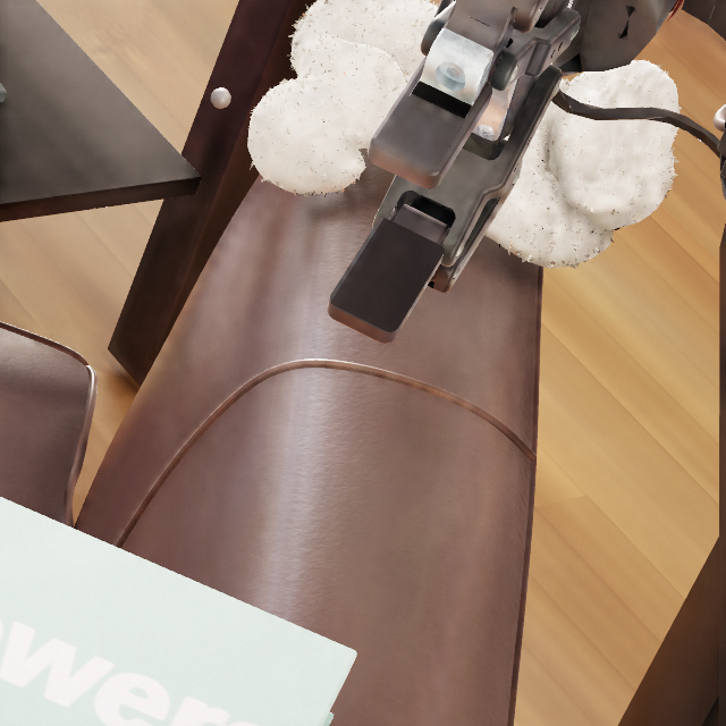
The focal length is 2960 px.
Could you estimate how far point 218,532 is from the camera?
1.090 m

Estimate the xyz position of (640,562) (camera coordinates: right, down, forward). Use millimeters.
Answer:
(211, 151, 2248)

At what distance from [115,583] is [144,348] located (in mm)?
1517

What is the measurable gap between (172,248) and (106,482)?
83.5 centimetres

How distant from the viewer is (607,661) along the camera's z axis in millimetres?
2136

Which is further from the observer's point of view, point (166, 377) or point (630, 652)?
point (630, 652)

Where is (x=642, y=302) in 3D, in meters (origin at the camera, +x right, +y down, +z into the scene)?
(0.241, -0.052, 2.552)

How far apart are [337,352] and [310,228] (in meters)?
0.090

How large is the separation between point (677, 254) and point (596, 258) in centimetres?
9.3

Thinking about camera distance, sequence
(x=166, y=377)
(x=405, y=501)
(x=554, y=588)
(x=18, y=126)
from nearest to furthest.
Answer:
(x=405, y=501) < (x=166, y=377) < (x=18, y=126) < (x=554, y=588)

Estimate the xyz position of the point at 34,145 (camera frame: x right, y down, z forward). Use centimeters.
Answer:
(-22.6, -14.9, 203.2)

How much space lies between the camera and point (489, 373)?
3.855 feet

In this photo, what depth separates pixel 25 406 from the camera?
1.367 m

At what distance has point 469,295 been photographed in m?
1.210

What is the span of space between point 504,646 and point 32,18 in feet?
3.911

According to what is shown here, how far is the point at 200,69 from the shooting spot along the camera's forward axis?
2604 millimetres

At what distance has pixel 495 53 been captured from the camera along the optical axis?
2.654ft

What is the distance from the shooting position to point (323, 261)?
1202 mm

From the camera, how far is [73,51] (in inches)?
84.60

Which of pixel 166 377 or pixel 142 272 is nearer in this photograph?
pixel 166 377

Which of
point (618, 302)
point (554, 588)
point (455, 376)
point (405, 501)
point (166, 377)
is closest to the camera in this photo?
point (405, 501)

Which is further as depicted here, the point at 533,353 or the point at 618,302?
the point at 618,302

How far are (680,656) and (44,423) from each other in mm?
344
